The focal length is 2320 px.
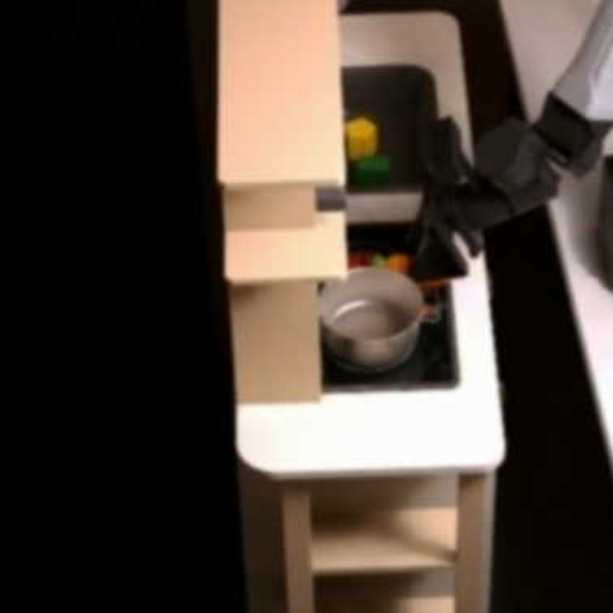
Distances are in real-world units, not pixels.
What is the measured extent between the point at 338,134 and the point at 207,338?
3.865ft

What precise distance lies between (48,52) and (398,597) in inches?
57.51

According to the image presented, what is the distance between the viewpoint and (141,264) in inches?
140.86

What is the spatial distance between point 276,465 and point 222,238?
1.119 m

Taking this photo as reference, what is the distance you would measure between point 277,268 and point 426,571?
60.1cm

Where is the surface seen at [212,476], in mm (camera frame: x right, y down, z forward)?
(-132, 240, 3268)

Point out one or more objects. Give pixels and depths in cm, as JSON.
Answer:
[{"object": "yellow block", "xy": [362, 136], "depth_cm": 296.6}, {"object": "pot", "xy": [367, 336], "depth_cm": 267.4}]

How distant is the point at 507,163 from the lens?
8.379ft

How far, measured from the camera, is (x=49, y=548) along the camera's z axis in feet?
10.444

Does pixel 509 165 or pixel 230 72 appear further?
pixel 509 165

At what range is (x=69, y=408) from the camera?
3.368 m

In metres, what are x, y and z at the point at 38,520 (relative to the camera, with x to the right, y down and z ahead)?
(-0.373, 0.298, 3.219)

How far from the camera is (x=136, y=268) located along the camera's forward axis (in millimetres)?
3573

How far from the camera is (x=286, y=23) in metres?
2.448

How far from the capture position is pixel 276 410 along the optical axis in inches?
102.51

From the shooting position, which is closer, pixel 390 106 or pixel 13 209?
pixel 390 106

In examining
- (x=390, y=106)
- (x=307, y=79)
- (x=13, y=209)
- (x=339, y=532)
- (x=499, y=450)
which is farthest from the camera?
(x=13, y=209)

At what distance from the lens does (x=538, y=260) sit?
11.716ft
